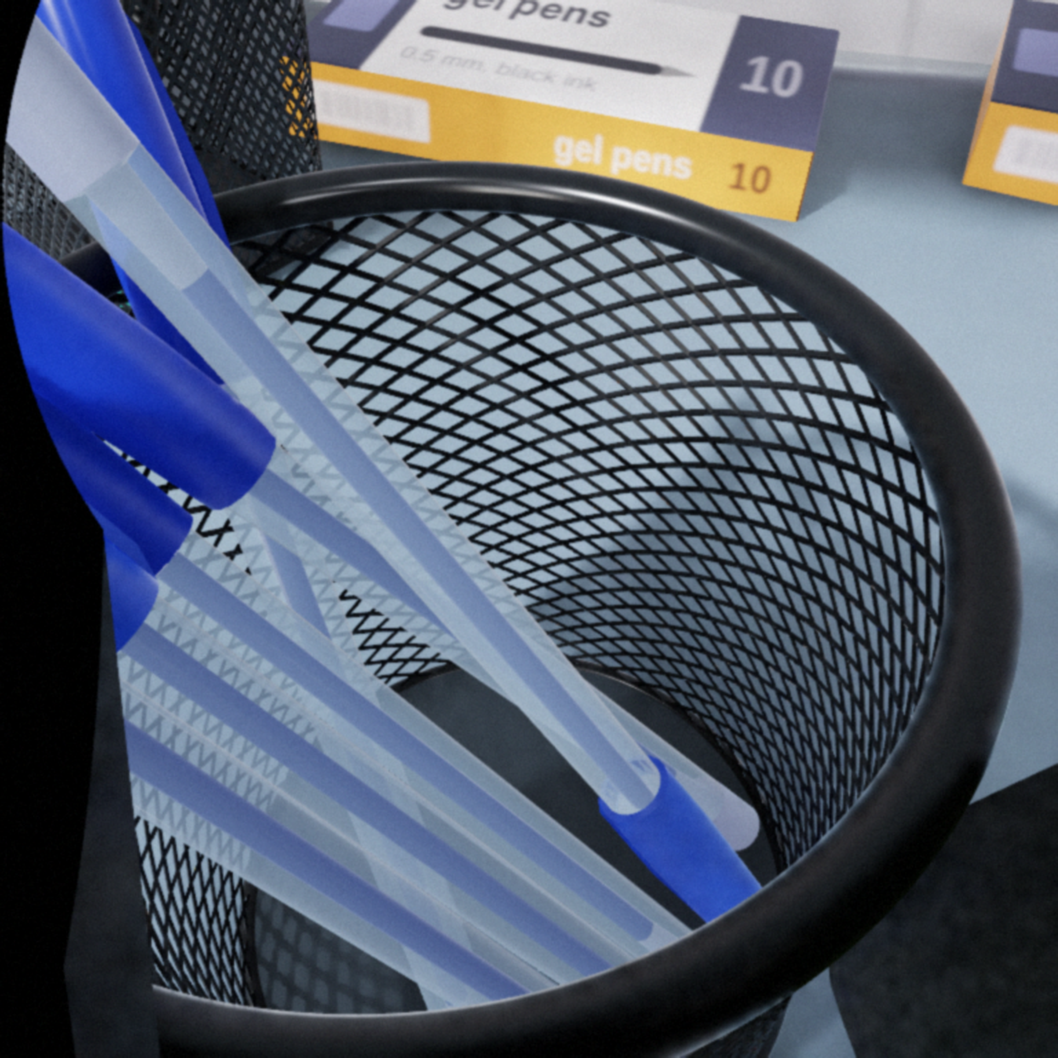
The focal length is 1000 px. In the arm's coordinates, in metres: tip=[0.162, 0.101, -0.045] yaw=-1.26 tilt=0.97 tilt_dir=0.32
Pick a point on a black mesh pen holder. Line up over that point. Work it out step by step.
Black mesh pen holder: at (215, 171)
Where the gripper would land: (481, 885)
Offset right in the picture ≈ -0.069 m
Offset up in the picture ≈ 0.174 m
Picture right, in the arm's axes = (cos(yaw), sin(yaw)) = (cos(-1.26), sin(-1.26)) = (0.306, -0.952)
Picture up, in the arm's axes = (-sin(yaw), cos(yaw)) = (0.952, 0.306)
Move = offset right × picture right + offset up × picture up = -0.069 × (0.306, -0.952) + 0.174 × (0.952, 0.306) = (0.145, 0.119) m
New position = tip + move = (0.162, 0.101) + (0.145, 0.119) = (0.307, 0.220) m
Length of the move = √(0.145² + 0.119²) = 0.188 m
Lined up already (within 0.02 m)? 0.188 ≥ 0.02, so no
